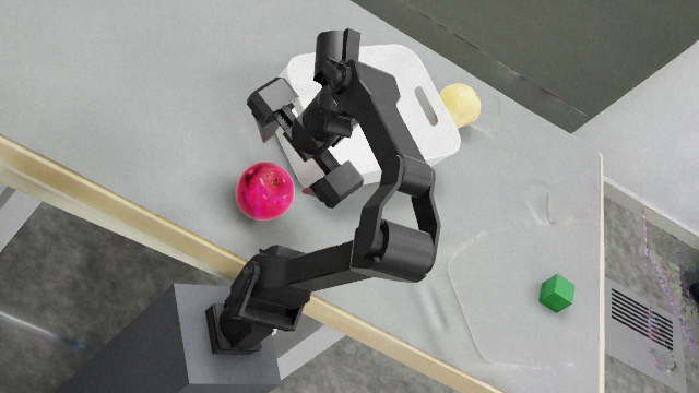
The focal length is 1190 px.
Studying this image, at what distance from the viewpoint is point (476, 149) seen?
6.777 ft

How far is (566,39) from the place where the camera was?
9.803 ft

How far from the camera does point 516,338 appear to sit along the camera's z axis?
1.891 meters

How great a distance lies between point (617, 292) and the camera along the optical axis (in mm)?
3387

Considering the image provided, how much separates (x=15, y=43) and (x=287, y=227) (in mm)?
458

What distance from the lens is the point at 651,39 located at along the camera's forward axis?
2.954 m

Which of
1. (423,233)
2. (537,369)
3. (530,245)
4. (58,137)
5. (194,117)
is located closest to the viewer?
(423,233)

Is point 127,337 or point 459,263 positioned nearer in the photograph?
point 127,337

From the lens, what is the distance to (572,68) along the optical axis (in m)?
3.061

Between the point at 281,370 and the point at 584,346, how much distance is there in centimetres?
67.0

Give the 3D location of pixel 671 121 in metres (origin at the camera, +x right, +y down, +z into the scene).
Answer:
(0.897, -0.209, 3.307)

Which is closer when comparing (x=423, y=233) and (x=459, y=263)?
(x=423, y=233)

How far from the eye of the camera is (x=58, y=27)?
165.9 centimetres

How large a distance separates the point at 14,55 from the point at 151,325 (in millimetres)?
408

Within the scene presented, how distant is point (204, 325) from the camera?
1562 millimetres

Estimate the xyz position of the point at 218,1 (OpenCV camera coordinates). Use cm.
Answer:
(-20.6, -30.8, 187.1)

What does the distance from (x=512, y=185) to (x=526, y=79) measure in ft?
3.578
